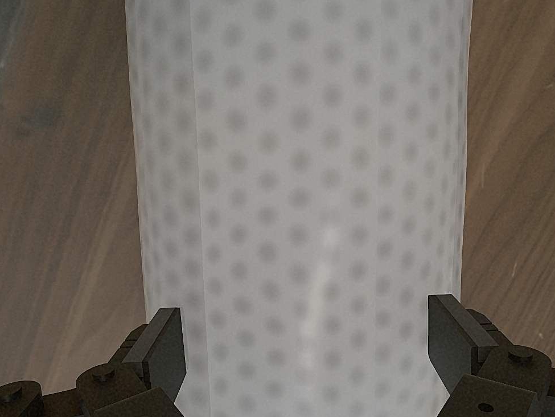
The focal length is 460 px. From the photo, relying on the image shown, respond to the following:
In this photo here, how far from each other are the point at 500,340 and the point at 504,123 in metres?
0.171

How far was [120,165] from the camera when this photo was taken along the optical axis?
24.0cm

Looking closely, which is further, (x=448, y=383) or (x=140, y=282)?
(x=140, y=282)

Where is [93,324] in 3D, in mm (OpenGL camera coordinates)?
(-100, -63, -253)

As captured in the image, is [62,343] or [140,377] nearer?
[140,377]

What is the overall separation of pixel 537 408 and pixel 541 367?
16mm

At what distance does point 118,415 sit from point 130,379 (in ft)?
0.071

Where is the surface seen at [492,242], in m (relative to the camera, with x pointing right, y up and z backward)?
(0.123, -0.019, -0.266)

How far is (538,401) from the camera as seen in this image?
0.086m

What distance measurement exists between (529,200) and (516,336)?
3.24 inches

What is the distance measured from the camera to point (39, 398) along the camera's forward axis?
100 mm

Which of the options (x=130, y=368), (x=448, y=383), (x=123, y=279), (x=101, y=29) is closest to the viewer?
(x=130, y=368)

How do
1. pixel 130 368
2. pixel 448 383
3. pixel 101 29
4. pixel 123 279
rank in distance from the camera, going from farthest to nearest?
pixel 123 279, pixel 101 29, pixel 448 383, pixel 130 368

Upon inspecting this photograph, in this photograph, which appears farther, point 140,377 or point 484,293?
point 484,293

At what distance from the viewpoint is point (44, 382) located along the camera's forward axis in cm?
25.7

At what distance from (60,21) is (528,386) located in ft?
0.792

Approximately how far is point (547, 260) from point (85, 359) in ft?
0.887

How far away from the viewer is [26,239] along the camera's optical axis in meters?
0.243

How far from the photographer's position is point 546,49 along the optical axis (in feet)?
0.818

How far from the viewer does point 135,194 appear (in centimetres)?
24.3

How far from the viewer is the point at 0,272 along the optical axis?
24.4 cm

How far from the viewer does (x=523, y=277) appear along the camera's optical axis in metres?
0.271

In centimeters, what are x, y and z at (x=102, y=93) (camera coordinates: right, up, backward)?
(-8.8, 5.8, -23.4)
